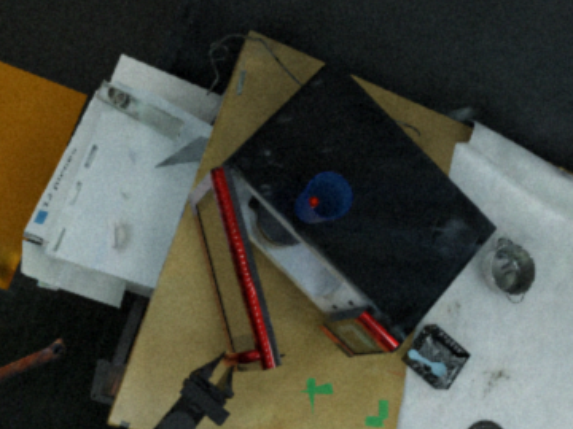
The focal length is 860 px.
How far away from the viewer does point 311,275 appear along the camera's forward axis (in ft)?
6.052

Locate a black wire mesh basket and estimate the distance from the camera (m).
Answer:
(432, 329), 1.891 m

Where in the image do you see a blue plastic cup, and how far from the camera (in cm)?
(333,199), 158.8 cm

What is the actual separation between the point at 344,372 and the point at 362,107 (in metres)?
0.591

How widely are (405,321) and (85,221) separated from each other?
82.2 centimetres

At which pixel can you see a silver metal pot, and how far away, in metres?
(514, 266), 2.053 metres

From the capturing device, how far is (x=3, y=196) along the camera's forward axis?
8.066ft

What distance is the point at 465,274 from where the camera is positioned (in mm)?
2014

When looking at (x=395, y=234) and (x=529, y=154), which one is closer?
(x=395, y=234)

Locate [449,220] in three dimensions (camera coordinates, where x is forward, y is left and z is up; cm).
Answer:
(169.9, -32.5, -1.1)

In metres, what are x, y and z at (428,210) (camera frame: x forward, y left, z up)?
(1.690, -0.282, 0.008)

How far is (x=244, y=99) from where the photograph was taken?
76.22 inches

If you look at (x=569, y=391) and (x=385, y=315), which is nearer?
(x=385, y=315)

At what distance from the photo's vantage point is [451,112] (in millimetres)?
2108

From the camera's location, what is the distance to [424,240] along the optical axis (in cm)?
167.6

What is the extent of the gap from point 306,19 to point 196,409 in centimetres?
88.6

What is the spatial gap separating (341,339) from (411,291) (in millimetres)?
234

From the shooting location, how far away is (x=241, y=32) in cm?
206.7

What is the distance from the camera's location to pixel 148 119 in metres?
2.122
